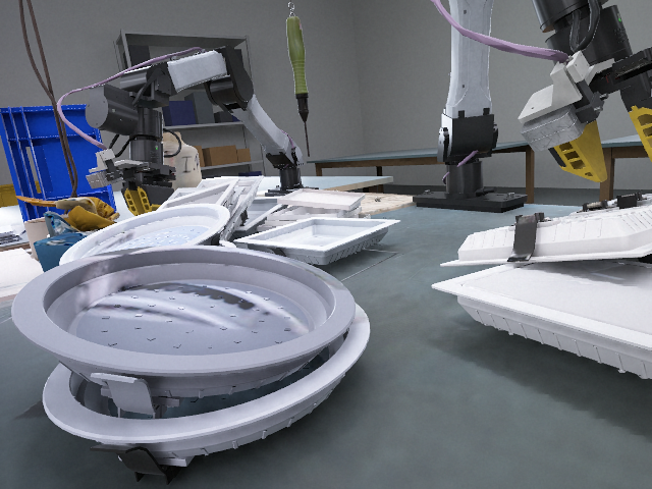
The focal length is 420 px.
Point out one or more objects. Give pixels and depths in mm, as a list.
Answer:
- square light (635, 228): 263 mm
- round housing (168, 316): 238 mm
- square housing (335, 245): 426 mm

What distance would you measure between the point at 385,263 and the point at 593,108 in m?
0.234

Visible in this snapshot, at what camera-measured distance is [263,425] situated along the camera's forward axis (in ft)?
0.581

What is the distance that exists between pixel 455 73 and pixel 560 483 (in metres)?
0.618

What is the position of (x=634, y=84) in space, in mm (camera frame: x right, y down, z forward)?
(246, -128, 335)

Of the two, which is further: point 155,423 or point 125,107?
point 125,107

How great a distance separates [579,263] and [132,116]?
696mm

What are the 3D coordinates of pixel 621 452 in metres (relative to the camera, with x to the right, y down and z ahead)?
(0.119, 0.084, 0.169)

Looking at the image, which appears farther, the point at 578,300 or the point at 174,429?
the point at 578,300

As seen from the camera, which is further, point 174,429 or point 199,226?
point 199,226

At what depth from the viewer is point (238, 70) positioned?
948mm

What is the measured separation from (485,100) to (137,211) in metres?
0.626

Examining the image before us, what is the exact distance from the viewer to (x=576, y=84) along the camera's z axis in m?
0.316

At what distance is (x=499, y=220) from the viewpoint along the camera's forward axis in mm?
609

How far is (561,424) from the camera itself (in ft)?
0.619

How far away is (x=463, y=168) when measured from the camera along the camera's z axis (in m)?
0.705

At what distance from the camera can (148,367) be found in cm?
15.4

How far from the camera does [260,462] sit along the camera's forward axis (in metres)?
0.186
